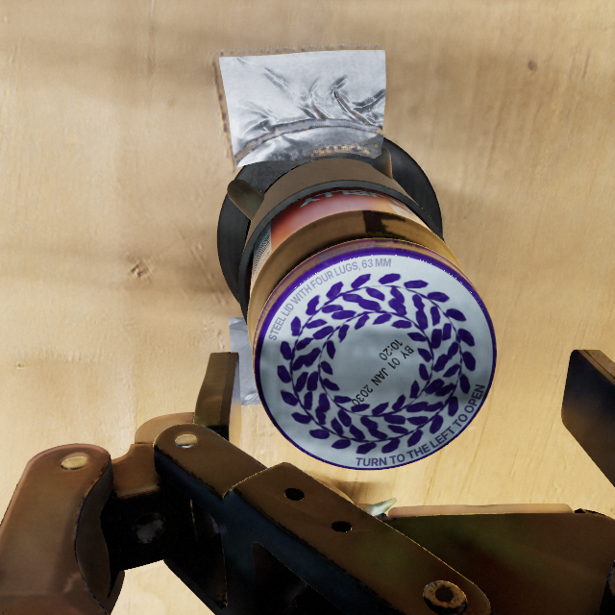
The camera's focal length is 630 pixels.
Prompt: the depth at the black holder located at (255, 203)?
Response: 26.6 cm.

Prompt: the depth at the spot at pixel (315, 276)?
Response: 16.0 cm.

Prompt: the depth at the spot at pixel (400, 502)?
Response: 35.1 cm.

Prompt: the depth at the spot at pixel (190, 367)?
Response: 31.5 cm.

Prompt: the depth at the spot at pixel (462, 85)?
Response: 27.6 cm.

Prompt: the depth at the spot at pixel (397, 549)?
Response: 8.3 cm.

